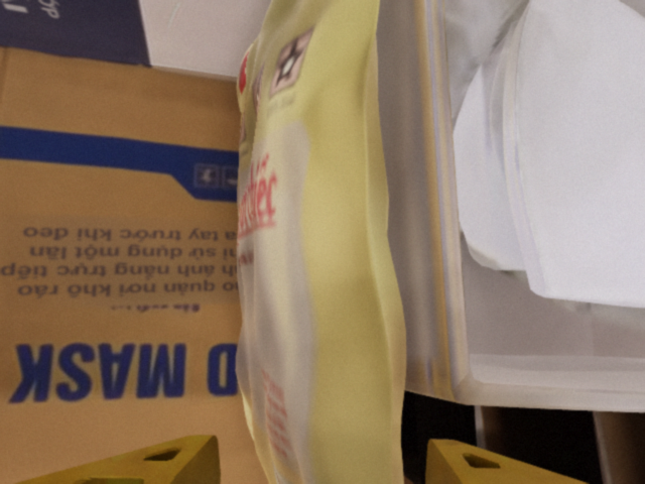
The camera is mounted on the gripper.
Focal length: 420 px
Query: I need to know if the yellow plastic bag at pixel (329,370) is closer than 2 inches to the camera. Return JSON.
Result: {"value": false}
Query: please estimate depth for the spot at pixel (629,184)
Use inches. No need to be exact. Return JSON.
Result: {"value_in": 6}
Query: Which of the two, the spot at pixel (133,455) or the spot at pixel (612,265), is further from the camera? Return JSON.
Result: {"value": "spot at pixel (612,265)"}
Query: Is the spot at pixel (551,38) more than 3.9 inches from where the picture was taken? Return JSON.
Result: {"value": true}
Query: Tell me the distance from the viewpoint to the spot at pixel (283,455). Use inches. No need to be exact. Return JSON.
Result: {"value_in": 4}
